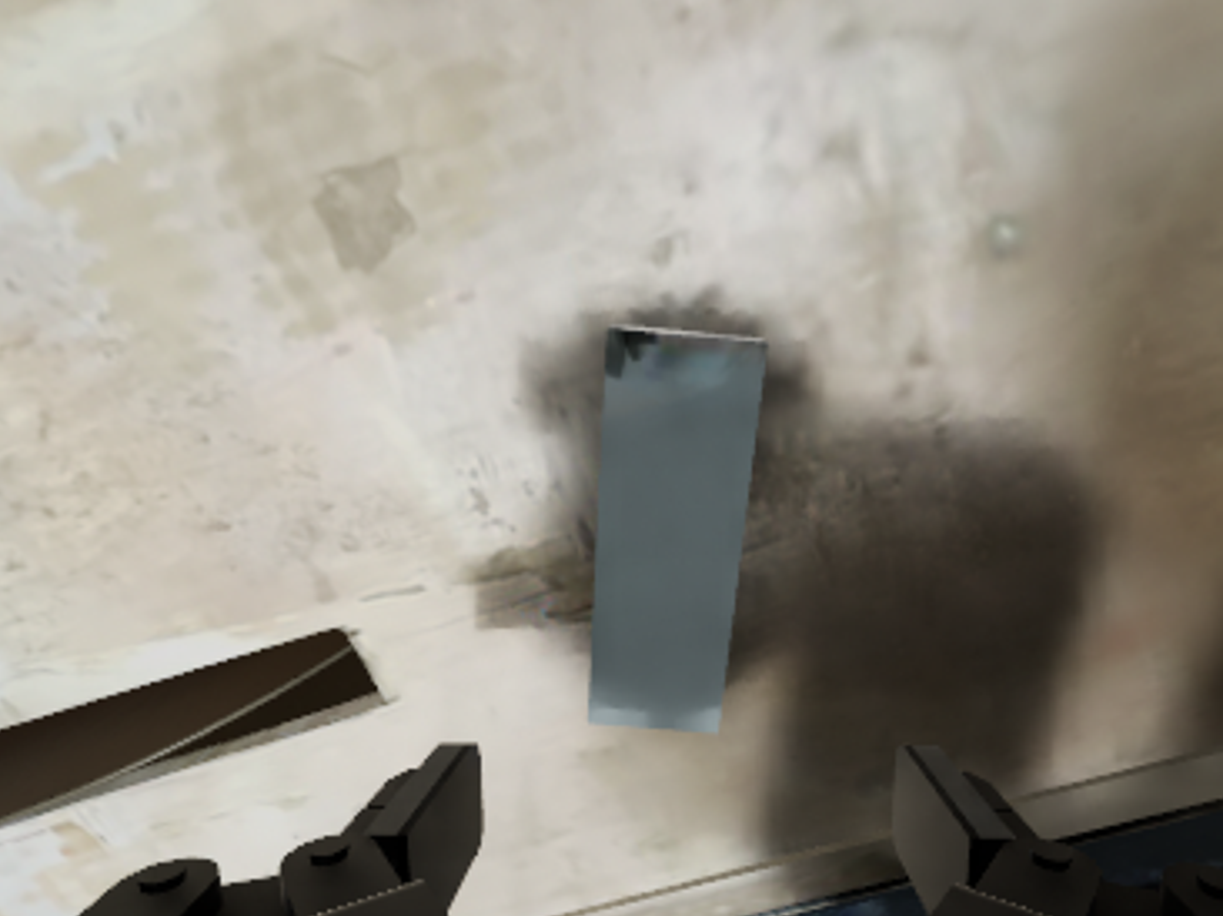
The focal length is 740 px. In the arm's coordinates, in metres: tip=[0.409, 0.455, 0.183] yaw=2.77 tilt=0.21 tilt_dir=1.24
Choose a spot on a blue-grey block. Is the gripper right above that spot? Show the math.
Blue-grey block: pixel (710, 406)
Going straight down, the gripper lands at: (684, 564)
Offset right in the picture ≈ 0.008 m
Offset up in the picture ≈ 0.056 m
Picture right, in the arm's axes = (cos(yaw), sin(yaw)) = (cos(2.77), sin(2.77)) = (-0.932, 0.363)
Picture up, in the arm's axes = (-sin(yaw), cos(yaw)) = (-0.363, -0.932)
Move = offset right · picture right + offset up · picture up = 0.008 · (-0.932, 0.363) + 0.056 · (-0.363, -0.932) = (-0.028, -0.049) m
New position = tip + move = (0.409, 0.455) + (-0.028, -0.049) = (0.381, 0.406) m
Length of the move = √((-0.028)² + (-0.049)²) = 0.056 m
Lined up (within 0.02 m)? 0.056 ≥ 0.02, so no
